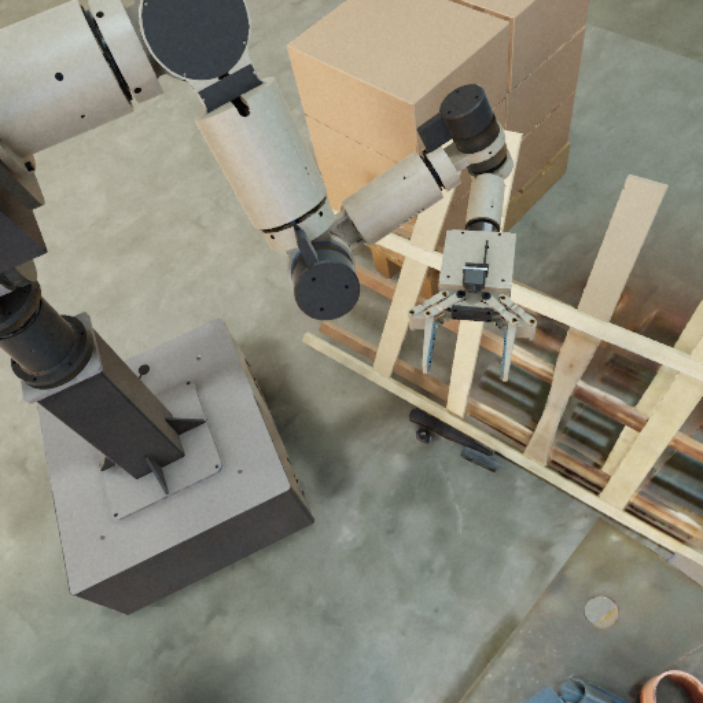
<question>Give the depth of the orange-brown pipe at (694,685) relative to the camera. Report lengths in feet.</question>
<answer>2.0 ft</answer>
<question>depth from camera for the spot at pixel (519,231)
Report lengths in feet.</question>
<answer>6.4 ft</answer>
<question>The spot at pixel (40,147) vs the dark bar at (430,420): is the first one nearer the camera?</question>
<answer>Yes</answer>
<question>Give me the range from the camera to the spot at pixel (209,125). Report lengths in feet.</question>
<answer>2.2 ft</answer>
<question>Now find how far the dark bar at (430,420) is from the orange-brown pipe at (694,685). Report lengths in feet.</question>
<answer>3.5 ft</answer>
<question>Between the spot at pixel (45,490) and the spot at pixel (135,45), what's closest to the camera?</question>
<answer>The spot at pixel (135,45)</answer>
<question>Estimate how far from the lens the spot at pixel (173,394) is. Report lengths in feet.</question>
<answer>4.9 ft</answer>
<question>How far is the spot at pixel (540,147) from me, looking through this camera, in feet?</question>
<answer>5.9 ft</answer>
